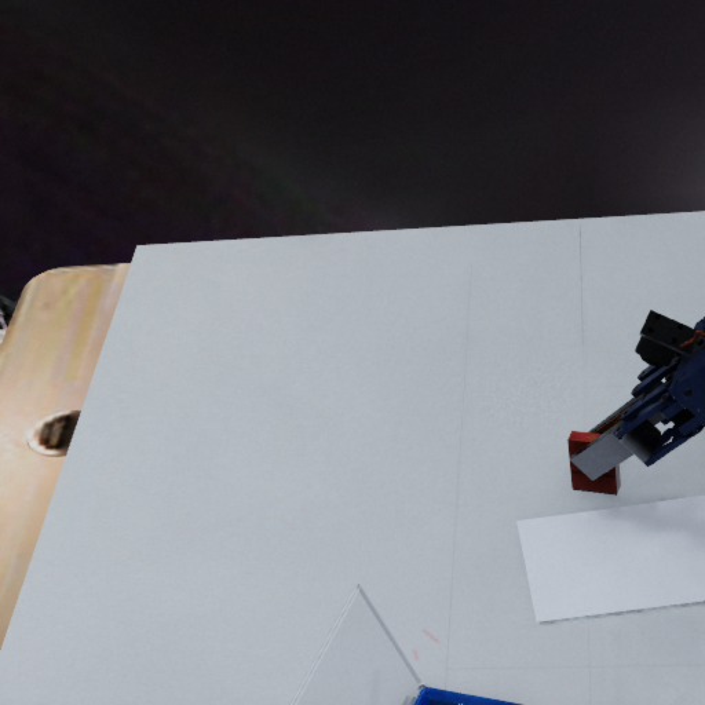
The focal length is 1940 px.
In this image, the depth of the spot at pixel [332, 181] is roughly 2.69 m.
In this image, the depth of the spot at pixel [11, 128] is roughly 2.61 m.
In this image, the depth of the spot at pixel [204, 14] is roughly 2.55 m.
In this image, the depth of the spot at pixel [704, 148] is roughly 2.62 m.
